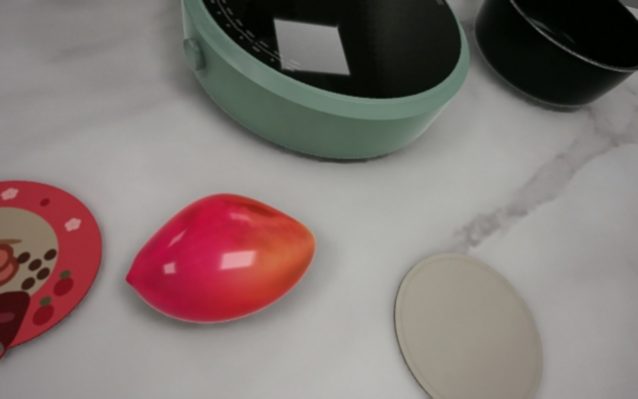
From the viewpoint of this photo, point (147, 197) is 28.7 centimeters away.
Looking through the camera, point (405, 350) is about 27.7 centimeters away.
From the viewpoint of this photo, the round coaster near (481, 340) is 29.7 centimeters away.
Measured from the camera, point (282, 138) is 32.3 centimeters away.
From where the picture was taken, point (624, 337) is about 33.6 centimeters away.
